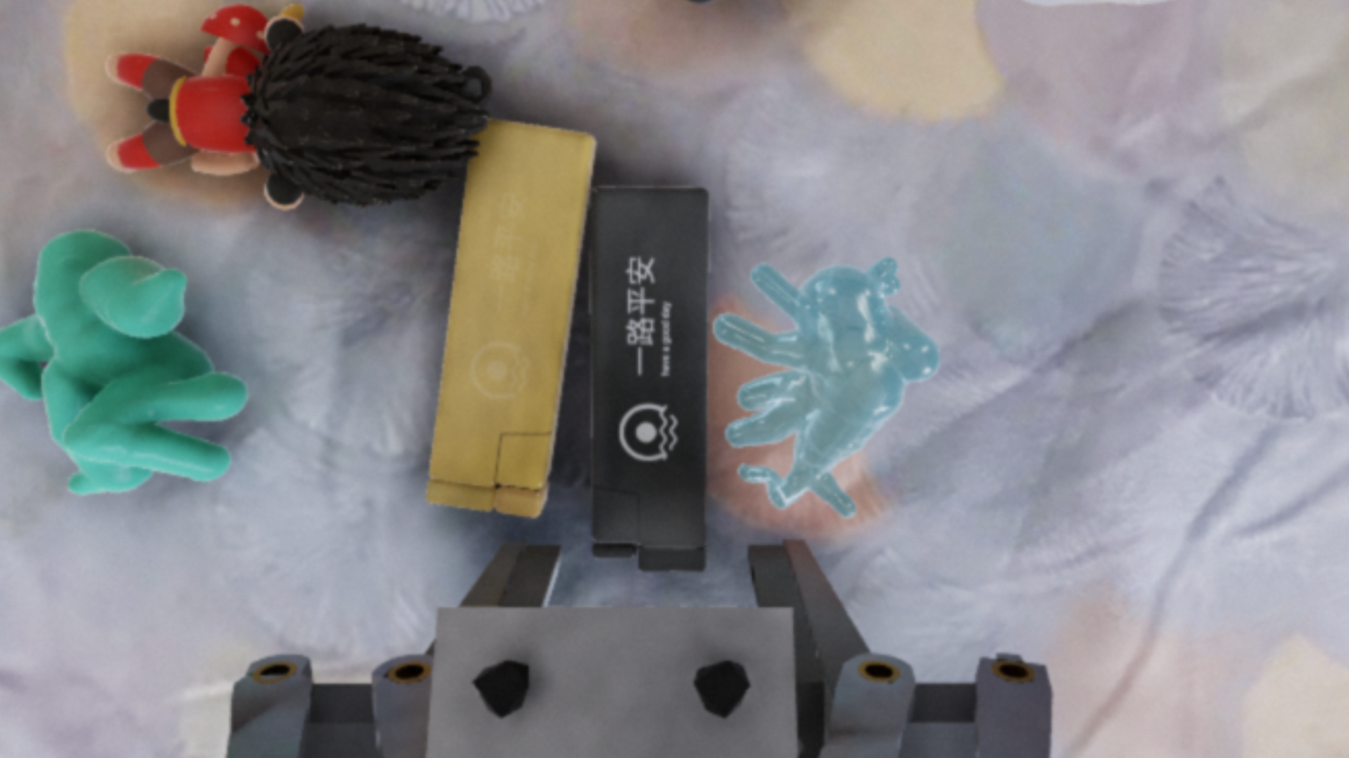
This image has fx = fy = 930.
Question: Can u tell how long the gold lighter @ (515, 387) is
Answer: 7.9 centimetres, roughly.

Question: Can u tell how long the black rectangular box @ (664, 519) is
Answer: 8.0 centimetres, roughly.

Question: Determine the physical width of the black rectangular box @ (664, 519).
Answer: I'd estimate 2.4 centimetres.

